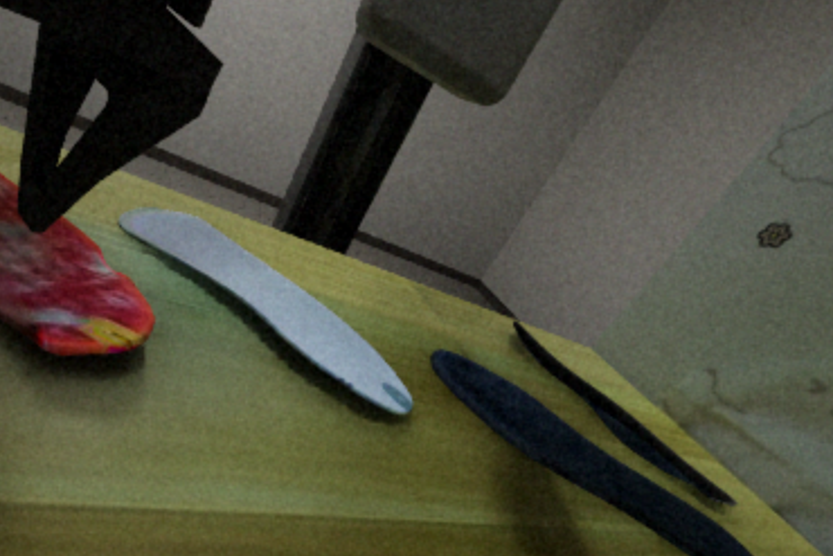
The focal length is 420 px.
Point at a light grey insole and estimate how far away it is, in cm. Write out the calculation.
Pixel: (257, 278)
Opposite edges: (139, 209), (411, 399)
Size in pixels = √((411 − 139)² + (399 − 209)²) = 332 px
Actual size ≈ 22.9 cm
Depth = focal length × actual size ÷ size in pixels = 420 × 22.9 ÷ 332 = 29.0 cm
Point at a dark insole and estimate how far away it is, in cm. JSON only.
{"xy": [631, 435], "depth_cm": 37.4}
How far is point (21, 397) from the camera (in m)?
0.149
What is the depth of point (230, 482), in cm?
15.9
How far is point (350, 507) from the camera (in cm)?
17.5
